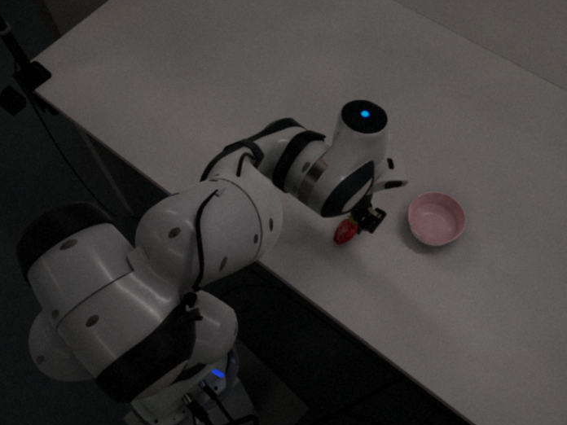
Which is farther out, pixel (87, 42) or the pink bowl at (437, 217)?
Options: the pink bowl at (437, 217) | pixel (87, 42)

pixel (87, 42)

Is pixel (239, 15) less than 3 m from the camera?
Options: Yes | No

Yes

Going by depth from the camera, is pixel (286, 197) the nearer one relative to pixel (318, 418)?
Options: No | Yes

Yes

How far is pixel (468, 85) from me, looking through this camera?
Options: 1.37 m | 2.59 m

1.37 m

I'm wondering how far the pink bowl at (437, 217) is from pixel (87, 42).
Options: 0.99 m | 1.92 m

0.99 m

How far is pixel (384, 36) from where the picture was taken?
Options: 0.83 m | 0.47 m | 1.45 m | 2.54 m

1.45 m

